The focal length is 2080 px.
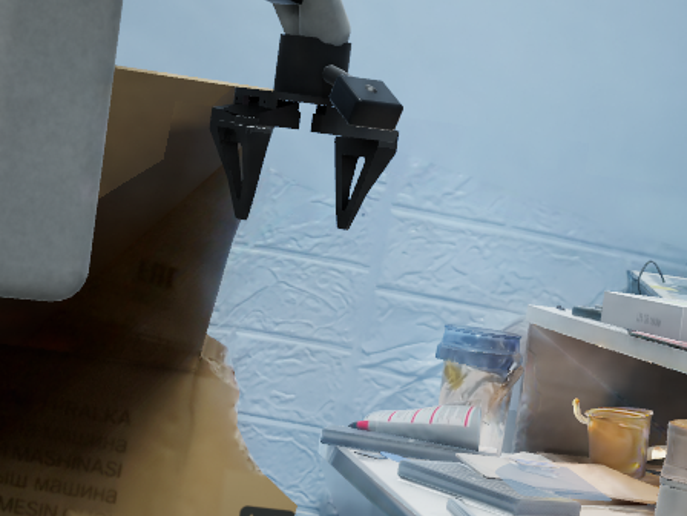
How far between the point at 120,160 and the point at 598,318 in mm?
436

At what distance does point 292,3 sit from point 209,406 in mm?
437

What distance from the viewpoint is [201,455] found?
6.159 feet

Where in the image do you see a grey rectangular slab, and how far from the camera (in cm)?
(474, 487), 161.3 cm

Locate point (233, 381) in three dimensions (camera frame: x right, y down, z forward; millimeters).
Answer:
(-99, 112, 1883)

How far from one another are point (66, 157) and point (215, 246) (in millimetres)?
577

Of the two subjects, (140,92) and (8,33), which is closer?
(8,33)

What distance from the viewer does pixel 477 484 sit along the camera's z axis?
5.312ft

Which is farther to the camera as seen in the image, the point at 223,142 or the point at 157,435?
the point at 157,435

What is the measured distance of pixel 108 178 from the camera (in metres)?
1.75

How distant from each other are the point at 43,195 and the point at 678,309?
1.886 ft

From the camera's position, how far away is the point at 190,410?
73.86 inches

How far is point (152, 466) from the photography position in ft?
6.13

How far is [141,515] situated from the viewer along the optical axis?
1868 millimetres

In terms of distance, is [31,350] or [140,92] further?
[31,350]

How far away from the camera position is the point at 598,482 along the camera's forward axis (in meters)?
1.73

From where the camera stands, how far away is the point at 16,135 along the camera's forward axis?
122.5cm

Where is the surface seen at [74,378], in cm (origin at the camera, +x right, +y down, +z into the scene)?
(-24.1, 10.8, 185.8)
